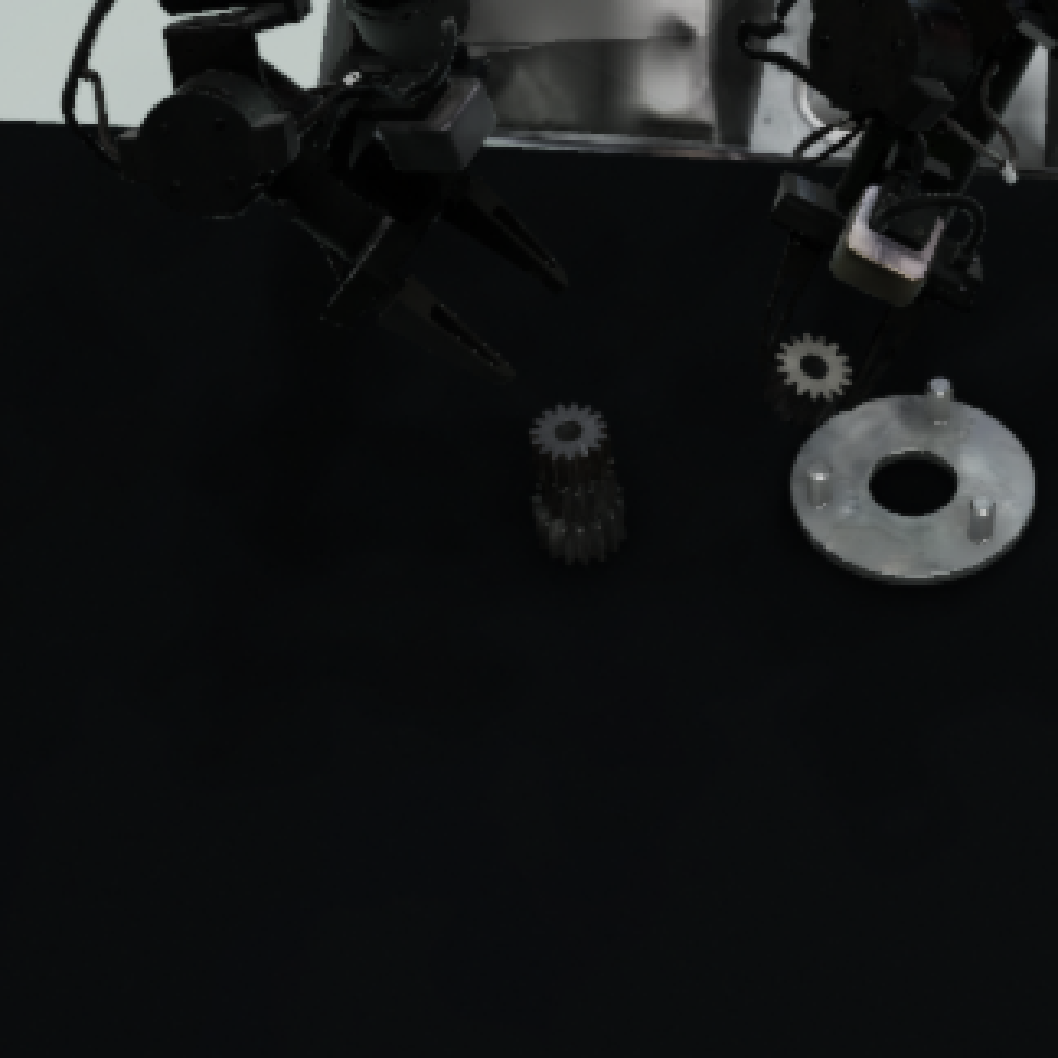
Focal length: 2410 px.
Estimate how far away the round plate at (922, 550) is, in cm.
139.9
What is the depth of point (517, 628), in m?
1.313
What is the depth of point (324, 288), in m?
1.483
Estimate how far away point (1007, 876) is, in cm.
120.1
